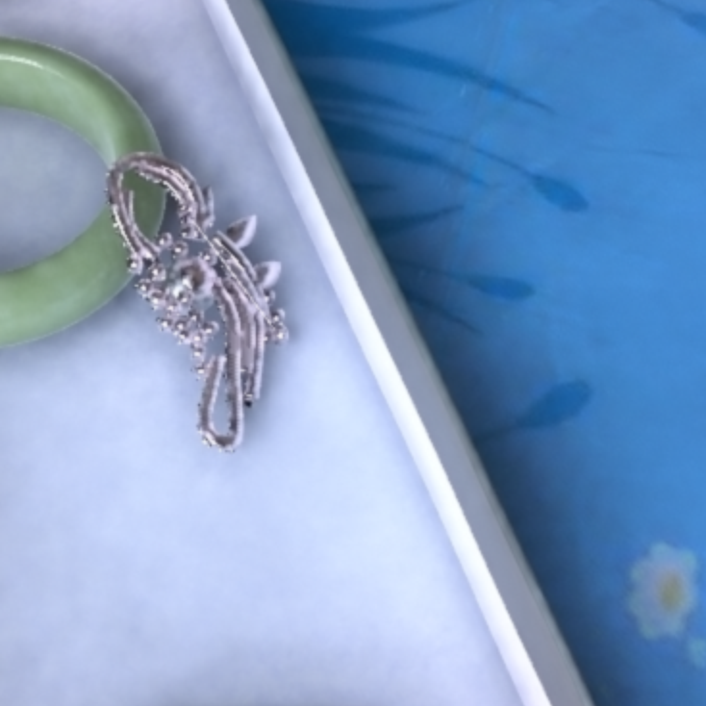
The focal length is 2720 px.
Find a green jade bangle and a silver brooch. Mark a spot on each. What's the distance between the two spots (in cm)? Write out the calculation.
Green jade bangle: at (56, 89), depth ~ 59.1 cm
Silver brooch: at (189, 295), depth ~ 55.9 cm
Gap across the image ~ 5.6 cm
Depth gap = 59.1 - 55.9 = 3.2 cm
Straight-line distance = sqrt(gap across the image**2 + depth gap**2) = sqrt(5.6**2 + 3.2**2) = 6.4 cm
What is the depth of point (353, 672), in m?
0.524
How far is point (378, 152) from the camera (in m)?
0.603
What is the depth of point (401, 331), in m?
0.539
